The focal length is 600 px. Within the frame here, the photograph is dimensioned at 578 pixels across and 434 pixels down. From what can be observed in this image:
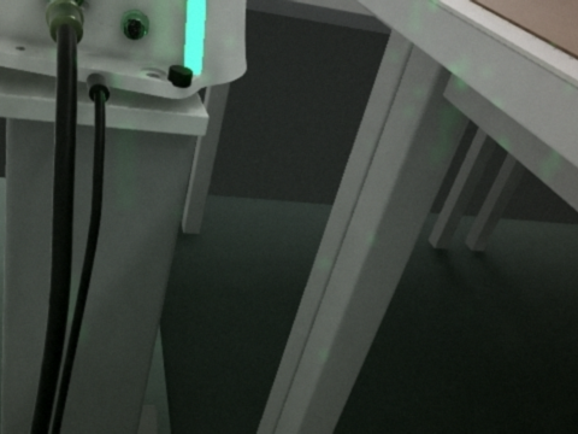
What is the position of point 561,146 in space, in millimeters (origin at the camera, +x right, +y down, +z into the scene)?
(98, -25, 219)

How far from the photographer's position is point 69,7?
1.015ft

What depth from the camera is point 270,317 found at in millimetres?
1215

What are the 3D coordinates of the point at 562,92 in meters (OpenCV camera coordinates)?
(0.098, -0.045, 0.220)

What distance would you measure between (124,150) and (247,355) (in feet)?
2.52

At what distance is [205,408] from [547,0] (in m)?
0.81

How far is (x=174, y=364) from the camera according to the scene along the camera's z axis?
1.04 metres

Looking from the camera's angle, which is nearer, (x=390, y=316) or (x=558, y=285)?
(x=390, y=316)

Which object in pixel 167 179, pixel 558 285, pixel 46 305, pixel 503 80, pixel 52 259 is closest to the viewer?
pixel 503 80

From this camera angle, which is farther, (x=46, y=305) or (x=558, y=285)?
(x=558, y=285)

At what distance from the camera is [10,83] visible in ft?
1.17

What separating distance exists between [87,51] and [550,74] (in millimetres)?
266

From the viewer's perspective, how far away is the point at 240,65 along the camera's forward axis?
1.395 feet

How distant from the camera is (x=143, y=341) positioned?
1.676 ft

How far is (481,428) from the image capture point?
43.53 inches

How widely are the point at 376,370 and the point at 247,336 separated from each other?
258 millimetres

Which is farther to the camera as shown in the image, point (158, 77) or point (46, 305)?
point (46, 305)

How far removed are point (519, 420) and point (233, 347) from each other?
0.56 meters

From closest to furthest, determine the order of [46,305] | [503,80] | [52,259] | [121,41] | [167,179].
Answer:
1. [503,80]
2. [52,259]
3. [121,41]
4. [167,179]
5. [46,305]

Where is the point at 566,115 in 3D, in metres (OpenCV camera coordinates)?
(0.099, -0.036, 0.218)

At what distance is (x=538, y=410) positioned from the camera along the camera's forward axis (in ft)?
3.89

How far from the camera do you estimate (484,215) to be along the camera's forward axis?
161.5 cm

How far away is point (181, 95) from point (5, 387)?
306mm
